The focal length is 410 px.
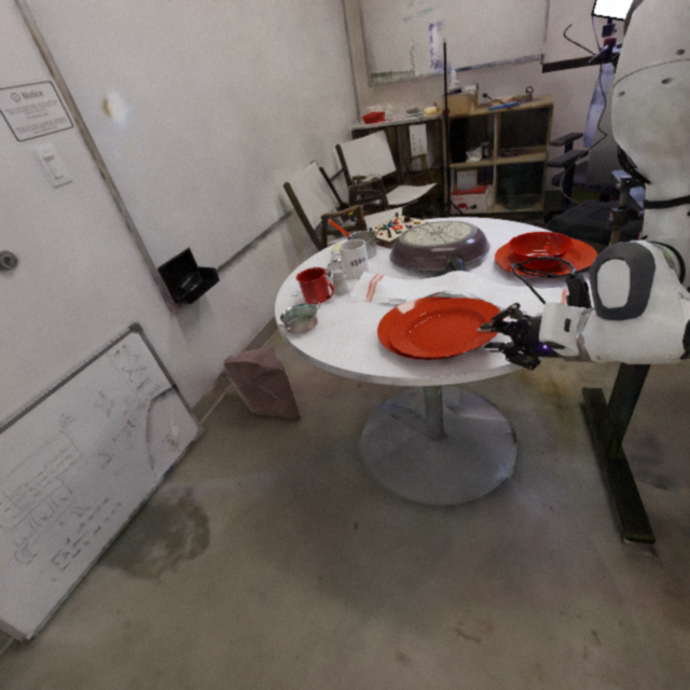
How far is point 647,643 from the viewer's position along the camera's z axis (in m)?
1.026

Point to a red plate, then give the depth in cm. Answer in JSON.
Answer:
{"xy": [454, 326], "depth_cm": 95.6}

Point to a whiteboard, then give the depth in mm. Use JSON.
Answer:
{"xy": [66, 520], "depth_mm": 1364}

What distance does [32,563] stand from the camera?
50.23 inches

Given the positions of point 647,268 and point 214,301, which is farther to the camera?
point 214,301

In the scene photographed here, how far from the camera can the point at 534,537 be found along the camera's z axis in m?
1.277

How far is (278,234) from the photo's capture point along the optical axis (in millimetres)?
2471

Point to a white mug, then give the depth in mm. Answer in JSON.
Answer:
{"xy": [352, 260], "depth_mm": 1239}

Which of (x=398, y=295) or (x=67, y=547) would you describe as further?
(x=67, y=547)

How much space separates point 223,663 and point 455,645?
2.115 ft

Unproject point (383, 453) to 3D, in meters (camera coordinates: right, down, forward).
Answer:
(0.150, 0.425, 1.610)

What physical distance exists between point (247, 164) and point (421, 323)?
1.592m

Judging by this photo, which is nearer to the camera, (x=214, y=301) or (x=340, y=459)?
(x=340, y=459)

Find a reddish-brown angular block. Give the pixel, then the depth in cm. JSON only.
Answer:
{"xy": [258, 389], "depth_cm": 180.4}

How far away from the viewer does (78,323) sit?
4.566 feet

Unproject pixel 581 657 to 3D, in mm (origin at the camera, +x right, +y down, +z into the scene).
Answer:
(592, 781, 1027)

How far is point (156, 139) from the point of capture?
1610 millimetres

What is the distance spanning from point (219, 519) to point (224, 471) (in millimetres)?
217

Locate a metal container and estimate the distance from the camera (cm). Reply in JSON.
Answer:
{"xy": [297, 320], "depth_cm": 113.8}

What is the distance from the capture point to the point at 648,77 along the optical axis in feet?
1.713

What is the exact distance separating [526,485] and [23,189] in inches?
72.82

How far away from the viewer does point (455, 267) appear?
1.136m
